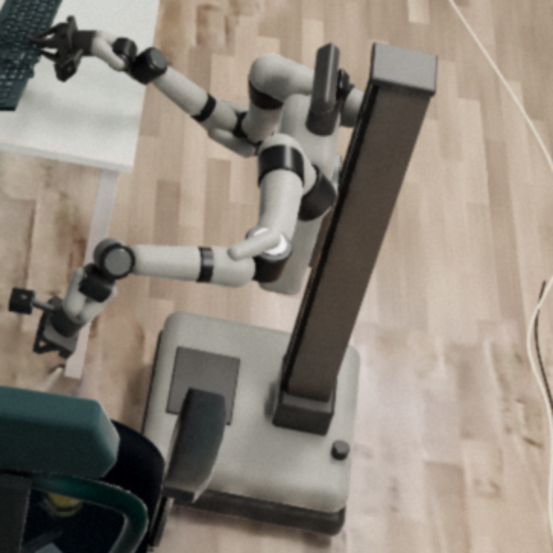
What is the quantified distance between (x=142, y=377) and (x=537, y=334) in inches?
41.51

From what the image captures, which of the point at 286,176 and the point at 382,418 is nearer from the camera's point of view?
the point at 286,176

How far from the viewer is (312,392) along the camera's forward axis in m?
4.178

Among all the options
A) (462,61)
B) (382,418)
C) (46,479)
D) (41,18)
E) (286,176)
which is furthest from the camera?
(462,61)

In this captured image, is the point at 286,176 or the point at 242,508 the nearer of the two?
the point at 286,176

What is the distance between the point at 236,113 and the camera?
406.5cm

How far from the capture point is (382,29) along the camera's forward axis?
18.415 feet

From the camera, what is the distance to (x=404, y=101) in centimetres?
354.8

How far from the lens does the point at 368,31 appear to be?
18.358ft

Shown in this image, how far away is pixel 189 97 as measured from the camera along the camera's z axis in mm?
3980

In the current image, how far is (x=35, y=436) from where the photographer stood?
2.956 meters

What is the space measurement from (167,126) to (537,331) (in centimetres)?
115.5

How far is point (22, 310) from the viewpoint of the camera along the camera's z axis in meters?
3.269

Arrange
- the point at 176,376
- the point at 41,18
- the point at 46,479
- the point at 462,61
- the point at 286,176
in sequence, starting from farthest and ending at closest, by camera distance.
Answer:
1. the point at 462,61
2. the point at 176,376
3. the point at 41,18
4. the point at 286,176
5. the point at 46,479

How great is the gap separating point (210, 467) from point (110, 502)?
46.3 centimetres

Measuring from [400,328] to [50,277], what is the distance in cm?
89.9

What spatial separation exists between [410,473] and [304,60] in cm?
148.0

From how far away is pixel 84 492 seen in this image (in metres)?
3.032

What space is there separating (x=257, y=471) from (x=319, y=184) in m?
0.850

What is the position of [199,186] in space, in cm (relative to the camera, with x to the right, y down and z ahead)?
(-20.5, -24.2, 501.3)

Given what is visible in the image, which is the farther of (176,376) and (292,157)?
(176,376)

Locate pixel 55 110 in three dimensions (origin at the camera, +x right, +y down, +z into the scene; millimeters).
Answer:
(-471, -355, 3989)

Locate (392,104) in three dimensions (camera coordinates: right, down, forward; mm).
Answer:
(220, -327, 3556)
